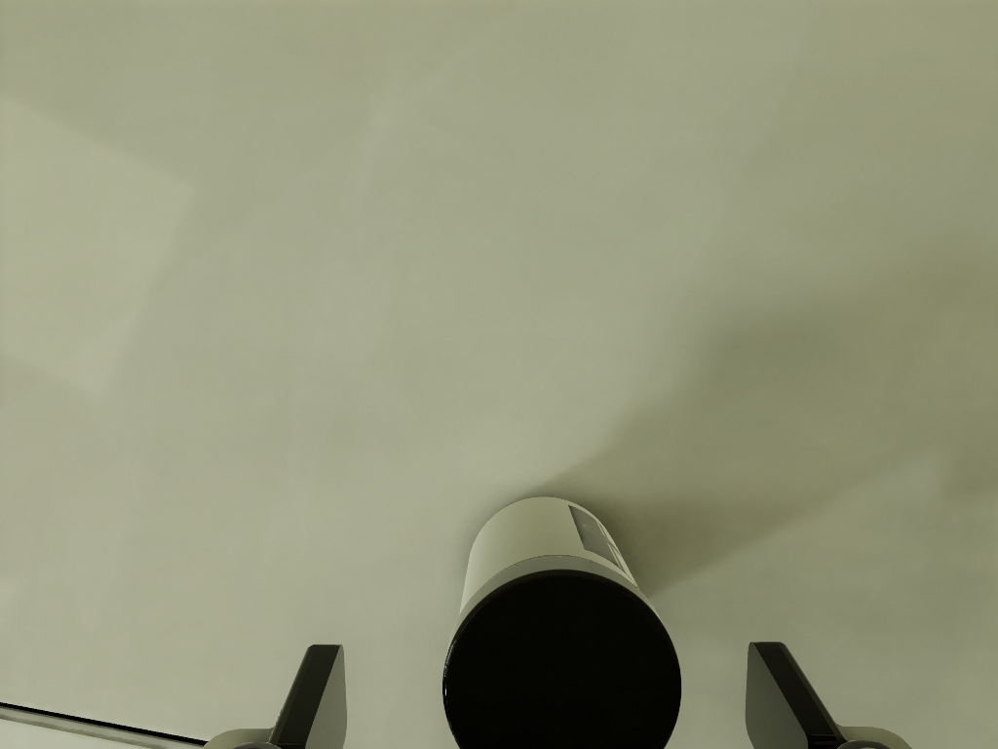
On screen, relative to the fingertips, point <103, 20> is higher.
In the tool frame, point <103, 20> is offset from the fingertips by 12 centimetres left, 15 centimetres up and 8 centimetres forward.
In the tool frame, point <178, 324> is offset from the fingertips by 10 centimetres left, 6 centimetres up and 7 centimetres forward.
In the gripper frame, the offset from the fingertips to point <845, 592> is 9 centimetres right, 1 centimetre down and 5 centimetres forward.
